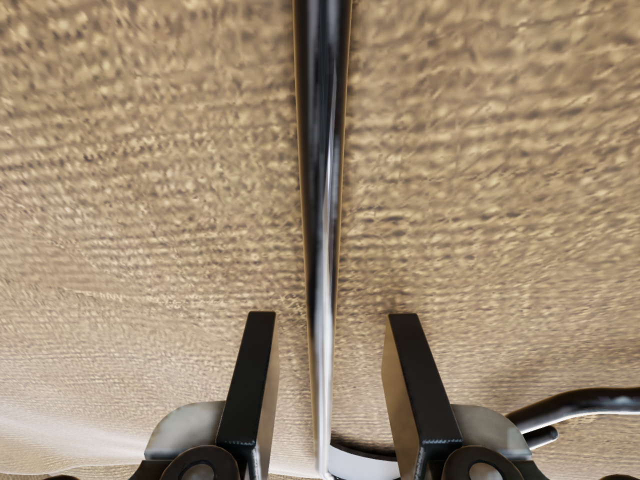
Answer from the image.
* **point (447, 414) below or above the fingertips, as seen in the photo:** below
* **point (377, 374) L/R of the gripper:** right
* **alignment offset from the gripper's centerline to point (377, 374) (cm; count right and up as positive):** 1.5, -2.6
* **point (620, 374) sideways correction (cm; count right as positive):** 8.6
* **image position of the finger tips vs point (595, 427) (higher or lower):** higher
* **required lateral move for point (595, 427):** right
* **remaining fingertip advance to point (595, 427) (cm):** 1.8
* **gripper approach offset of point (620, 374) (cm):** 0.7
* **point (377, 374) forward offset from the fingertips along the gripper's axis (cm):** 1.5
